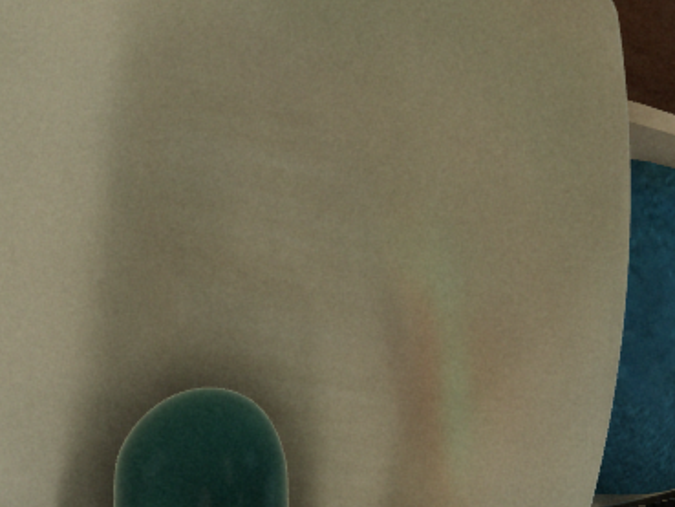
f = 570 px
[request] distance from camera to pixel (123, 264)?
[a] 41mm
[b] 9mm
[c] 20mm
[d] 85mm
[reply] [d] 85mm
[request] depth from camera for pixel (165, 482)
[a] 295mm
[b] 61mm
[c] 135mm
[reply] [b] 61mm
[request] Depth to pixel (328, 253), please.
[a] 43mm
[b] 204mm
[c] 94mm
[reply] [c] 94mm
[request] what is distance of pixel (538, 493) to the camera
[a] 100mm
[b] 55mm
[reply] [a] 100mm
